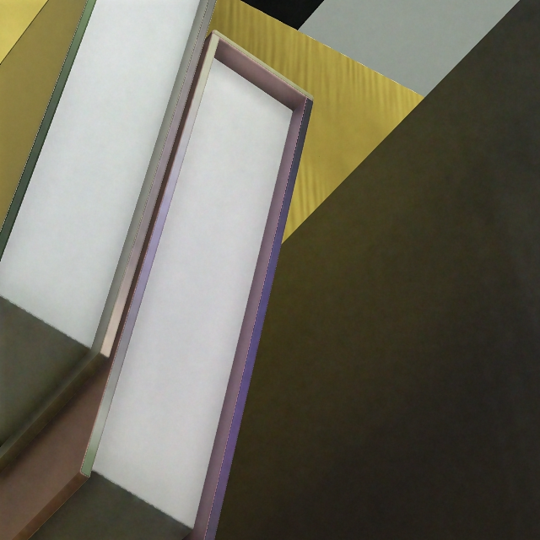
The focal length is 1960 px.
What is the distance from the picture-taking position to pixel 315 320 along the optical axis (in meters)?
0.532

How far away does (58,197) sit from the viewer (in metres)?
0.431

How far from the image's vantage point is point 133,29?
0.487 metres

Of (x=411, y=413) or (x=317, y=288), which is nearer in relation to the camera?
(x=411, y=413)

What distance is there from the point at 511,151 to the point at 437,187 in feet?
0.099

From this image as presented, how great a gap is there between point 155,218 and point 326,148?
51.8 centimetres

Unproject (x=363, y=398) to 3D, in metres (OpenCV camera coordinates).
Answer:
(0.023, 0.032, 0.493)

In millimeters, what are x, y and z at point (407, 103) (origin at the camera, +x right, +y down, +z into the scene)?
(71, -87, 1021)

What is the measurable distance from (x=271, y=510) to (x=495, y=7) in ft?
7.874

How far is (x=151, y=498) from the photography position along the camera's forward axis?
392 mm

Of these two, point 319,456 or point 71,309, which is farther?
point 319,456

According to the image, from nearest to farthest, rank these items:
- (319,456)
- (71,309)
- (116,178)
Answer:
1. (71,309)
2. (116,178)
3. (319,456)

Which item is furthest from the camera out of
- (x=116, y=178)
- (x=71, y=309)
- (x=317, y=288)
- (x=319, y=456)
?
(x=317, y=288)

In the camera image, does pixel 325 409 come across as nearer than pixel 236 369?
No

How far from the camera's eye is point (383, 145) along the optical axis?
539 millimetres

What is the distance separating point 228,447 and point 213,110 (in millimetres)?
111

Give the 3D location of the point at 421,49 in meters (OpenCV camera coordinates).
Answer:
(0.204, -0.297, 2.641)

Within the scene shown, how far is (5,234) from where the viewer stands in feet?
1.326

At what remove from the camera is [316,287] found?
1.769ft

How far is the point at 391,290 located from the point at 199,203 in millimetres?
68

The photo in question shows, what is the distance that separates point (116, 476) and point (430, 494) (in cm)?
9.1

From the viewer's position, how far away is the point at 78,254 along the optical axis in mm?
423

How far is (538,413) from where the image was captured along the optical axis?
426 mm
